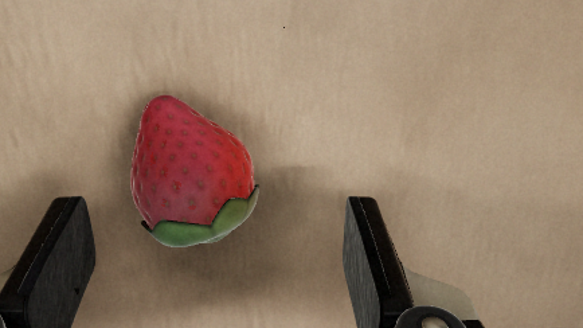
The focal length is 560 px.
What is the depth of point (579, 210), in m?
0.13
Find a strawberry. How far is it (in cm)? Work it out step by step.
Position in the image: (171, 184)
Edge pixels: (134, 147), (245, 219)
Apparent size = sqrt((245 - 134)**2 + (219 - 147)**2) = 132 px
Real size ~ 3.3 cm
Distance = focal length * real size / apparent size = 560 * 3.3 / 132 = 14.0 cm
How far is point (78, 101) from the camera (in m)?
0.14
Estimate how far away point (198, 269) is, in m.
0.17
